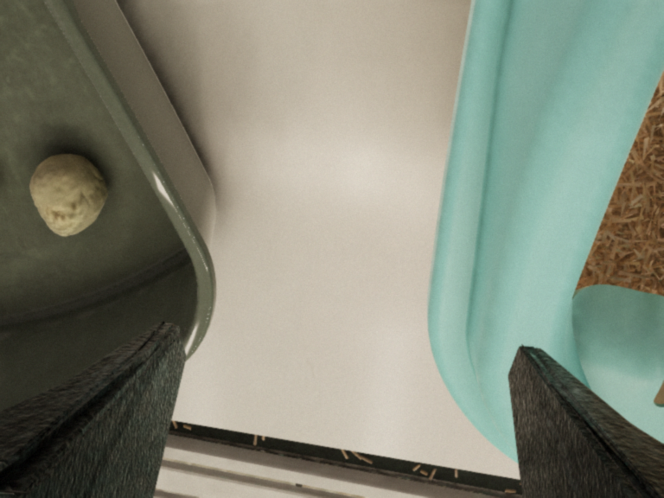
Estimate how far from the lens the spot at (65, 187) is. Roughly 333 millimetres from the viewpoint.
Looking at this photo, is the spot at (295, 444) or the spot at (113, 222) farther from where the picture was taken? The spot at (295, 444), it's more distant.
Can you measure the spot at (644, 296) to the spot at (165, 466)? Just about 321 millimetres.
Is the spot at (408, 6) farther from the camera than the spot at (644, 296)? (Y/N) Y
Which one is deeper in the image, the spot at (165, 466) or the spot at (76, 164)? I'd go with the spot at (165, 466).
